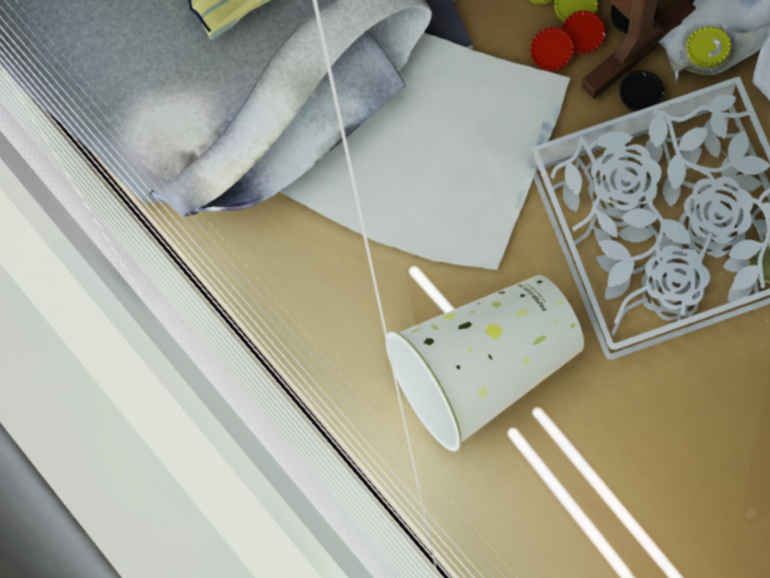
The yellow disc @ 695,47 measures 0.032 m across.
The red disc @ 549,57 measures 0.032 m across.
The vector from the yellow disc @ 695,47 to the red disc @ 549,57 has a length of 0.105 m.
